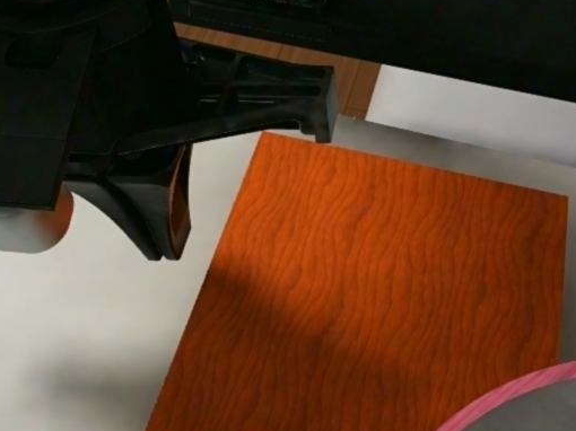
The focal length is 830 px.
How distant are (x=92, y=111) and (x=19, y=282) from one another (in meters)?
0.19

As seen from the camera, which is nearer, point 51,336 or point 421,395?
point 421,395

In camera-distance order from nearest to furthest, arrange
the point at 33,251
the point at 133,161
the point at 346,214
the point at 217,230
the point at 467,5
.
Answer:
the point at 33,251 → the point at 133,161 → the point at 346,214 → the point at 217,230 → the point at 467,5

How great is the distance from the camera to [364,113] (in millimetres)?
1583

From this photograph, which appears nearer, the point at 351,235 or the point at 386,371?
the point at 386,371

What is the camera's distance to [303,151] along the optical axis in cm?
42.1

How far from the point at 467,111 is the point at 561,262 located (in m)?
0.33

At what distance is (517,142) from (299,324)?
0.38m

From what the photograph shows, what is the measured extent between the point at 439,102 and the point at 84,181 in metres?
0.46

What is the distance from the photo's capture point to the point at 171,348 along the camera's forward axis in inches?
15.85

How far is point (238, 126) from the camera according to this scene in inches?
11.16

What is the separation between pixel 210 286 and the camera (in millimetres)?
368

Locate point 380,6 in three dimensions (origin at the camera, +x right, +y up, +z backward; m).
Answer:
(0.055, 0.125, -0.499)

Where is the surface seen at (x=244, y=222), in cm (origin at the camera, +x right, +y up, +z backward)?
(-2.1, -0.3, -39.1)

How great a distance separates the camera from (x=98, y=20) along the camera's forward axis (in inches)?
9.62

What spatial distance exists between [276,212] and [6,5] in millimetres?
180

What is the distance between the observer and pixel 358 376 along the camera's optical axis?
0.34m

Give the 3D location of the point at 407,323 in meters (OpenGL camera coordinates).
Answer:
(0.051, -0.046, -0.362)

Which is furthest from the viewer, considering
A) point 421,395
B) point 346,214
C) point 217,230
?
point 217,230

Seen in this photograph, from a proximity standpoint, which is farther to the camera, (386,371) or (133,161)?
(386,371)

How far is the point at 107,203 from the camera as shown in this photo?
0.32 meters

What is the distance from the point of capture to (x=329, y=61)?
65.80 inches

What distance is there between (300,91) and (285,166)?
0.426 ft
